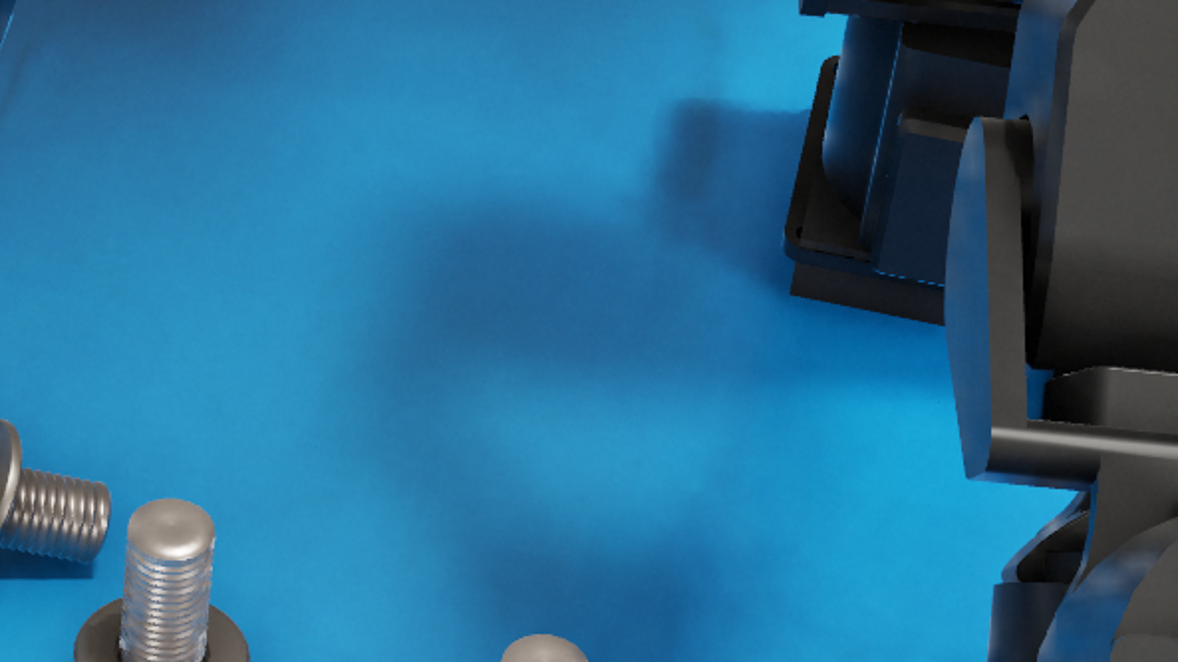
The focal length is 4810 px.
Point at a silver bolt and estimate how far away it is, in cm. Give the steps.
Pixel: (167, 595)
Edges: (123, 590), (210, 596)
Apparent span = √((210 − 123)² + (596 − 590)²) = 87 px
True span ≈ 1.6 cm
Distance = focal length × true span / apparent span = 4810 × 1.6 / 87 = 88.5 cm
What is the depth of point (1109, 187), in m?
0.678
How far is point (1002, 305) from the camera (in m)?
0.673
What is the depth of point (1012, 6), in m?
0.957
